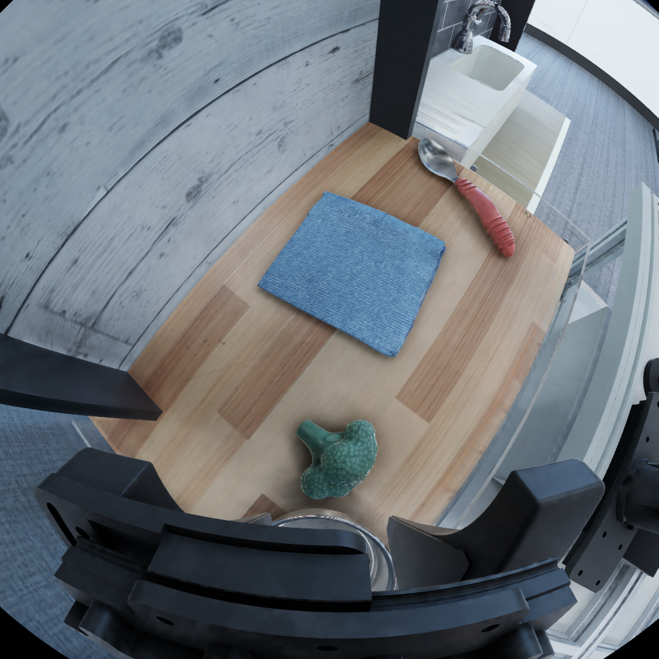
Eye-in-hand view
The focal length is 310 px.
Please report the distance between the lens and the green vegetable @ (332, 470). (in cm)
16.2
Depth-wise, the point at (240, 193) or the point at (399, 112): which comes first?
point at (240, 193)
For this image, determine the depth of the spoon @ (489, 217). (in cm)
22.3
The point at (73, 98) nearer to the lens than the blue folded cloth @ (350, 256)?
yep
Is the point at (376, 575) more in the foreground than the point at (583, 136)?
yep
